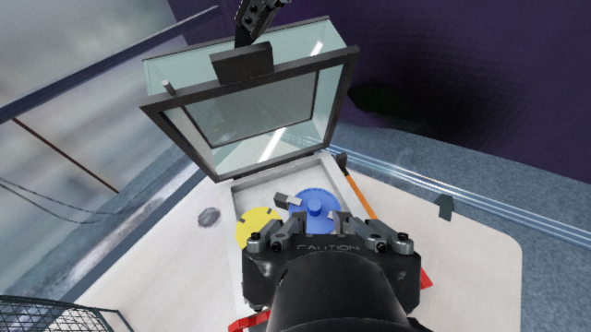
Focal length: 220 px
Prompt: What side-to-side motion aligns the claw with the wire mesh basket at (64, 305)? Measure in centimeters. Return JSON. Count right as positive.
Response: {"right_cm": -32.0}

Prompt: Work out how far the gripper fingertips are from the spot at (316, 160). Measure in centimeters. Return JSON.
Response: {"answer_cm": 19.0}

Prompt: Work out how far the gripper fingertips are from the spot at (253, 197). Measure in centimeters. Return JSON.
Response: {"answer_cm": 18.9}

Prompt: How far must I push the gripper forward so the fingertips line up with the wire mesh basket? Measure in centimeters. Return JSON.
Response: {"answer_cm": 1.3}

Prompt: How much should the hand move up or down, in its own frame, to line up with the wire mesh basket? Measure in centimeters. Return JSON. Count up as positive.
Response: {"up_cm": -13.0}

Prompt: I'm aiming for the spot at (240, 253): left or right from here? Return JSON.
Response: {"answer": "left"}

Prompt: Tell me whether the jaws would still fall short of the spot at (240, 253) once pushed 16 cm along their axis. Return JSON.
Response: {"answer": false}

